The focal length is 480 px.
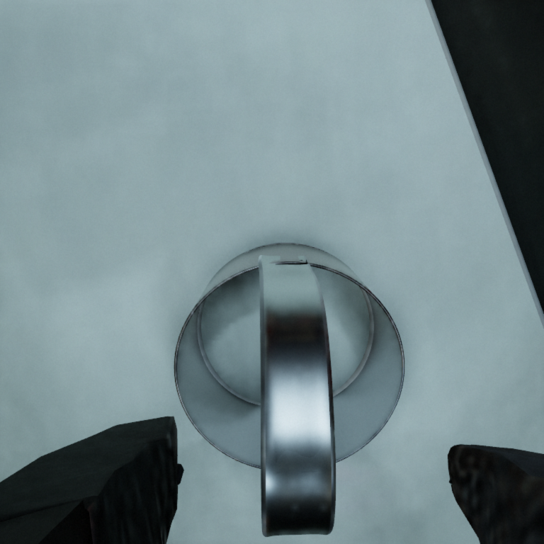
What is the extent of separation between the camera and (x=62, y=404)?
15.7cm

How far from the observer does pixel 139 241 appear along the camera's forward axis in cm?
14.6

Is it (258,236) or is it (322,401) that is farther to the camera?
(258,236)

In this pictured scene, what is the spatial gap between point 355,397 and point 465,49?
10.7cm

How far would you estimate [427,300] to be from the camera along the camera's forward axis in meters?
0.150

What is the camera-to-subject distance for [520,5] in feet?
0.452

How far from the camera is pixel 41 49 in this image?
13.5cm

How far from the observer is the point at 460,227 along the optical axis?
145mm

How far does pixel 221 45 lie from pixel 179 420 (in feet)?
0.380

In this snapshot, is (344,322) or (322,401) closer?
(322,401)

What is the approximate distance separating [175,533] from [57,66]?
15.4 centimetres

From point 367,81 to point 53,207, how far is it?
0.327ft

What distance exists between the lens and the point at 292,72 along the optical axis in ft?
0.448

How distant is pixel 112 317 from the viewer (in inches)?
5.93

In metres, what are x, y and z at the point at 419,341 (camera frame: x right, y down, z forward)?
(0.047, 0.022, 0.152)

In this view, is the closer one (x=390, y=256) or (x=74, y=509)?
(x=74, y=509)

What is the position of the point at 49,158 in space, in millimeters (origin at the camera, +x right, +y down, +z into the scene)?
(-65, -33, 141)
